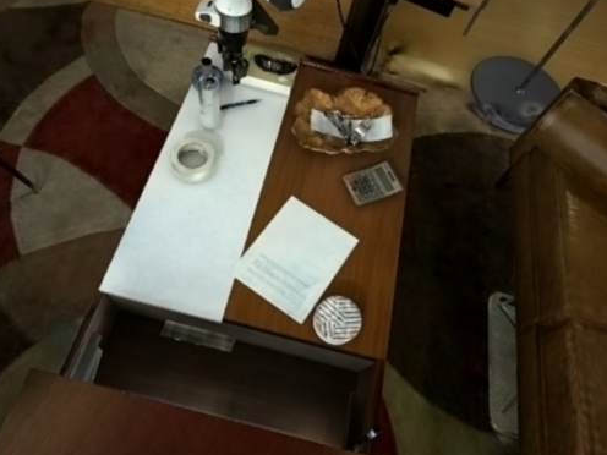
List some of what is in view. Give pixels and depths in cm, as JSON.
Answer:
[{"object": "large white sheet", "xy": [201, 219], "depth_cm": 112.2}, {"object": "brown wooden bowl", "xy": [350, 105], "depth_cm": 134.0}, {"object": "cream tape roll", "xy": [186, 170], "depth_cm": 113.4}, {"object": "rectangular white paper", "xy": [306, 262], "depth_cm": 111.5}, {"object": "white paper slip", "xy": [384, 127], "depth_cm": 130.0}, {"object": "calculator", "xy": [379, 182], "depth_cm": 124.3}]

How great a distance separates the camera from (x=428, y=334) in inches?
59.71

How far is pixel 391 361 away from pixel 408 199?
635mm

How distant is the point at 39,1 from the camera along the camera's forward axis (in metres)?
1.900

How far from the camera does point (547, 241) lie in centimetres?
133.9

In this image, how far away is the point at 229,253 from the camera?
1093 mm

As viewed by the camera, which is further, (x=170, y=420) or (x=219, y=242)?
(x=219, y=242)

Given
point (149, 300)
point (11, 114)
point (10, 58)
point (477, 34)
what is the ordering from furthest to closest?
1. point (477, 34)
2. point (10, 58)
3. point (11, 114)
4. point (149, 300)

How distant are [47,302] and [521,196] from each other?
161.1cm

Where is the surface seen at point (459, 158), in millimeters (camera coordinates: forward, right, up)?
(1887, 657, 292)

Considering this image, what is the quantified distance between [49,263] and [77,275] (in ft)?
0.337

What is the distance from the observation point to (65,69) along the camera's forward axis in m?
1.761

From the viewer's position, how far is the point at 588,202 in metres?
1.348

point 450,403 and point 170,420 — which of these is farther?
point 450,403

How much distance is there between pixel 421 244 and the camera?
65.76 inches

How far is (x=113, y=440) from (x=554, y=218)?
4.217ft

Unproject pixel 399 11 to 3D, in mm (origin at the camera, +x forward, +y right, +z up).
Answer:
(2271, 489, 1104)

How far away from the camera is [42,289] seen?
1.367 metres
